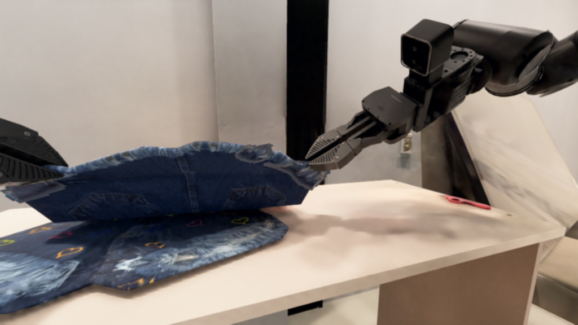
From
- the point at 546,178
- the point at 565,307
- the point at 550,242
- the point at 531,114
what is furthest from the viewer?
the point at 531,114

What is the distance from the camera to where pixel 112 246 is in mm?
266

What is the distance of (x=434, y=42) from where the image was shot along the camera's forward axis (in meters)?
0.209

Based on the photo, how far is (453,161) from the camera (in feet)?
2.478

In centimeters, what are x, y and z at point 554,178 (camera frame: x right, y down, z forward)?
(134.9, 7.9, 95.1)

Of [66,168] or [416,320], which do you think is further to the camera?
[416,320]

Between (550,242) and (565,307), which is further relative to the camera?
(550,242)

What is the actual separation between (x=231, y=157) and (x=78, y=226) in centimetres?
30.8

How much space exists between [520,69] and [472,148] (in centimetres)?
44.6

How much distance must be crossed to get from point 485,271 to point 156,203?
75.3 cm

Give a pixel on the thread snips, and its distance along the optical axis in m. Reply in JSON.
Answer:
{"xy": [452, 199], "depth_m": 0.502}

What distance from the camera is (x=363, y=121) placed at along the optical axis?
0.324m

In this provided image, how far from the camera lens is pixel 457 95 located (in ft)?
0.984

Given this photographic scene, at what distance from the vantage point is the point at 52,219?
11.74 inches

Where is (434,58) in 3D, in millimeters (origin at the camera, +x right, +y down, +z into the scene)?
(174, -124, 222)

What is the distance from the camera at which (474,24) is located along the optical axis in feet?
1.003

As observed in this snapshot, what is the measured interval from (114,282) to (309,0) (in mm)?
1048

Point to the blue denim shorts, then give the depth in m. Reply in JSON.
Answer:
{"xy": [184, 187], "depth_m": 0.321}

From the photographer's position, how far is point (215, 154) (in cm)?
27.5
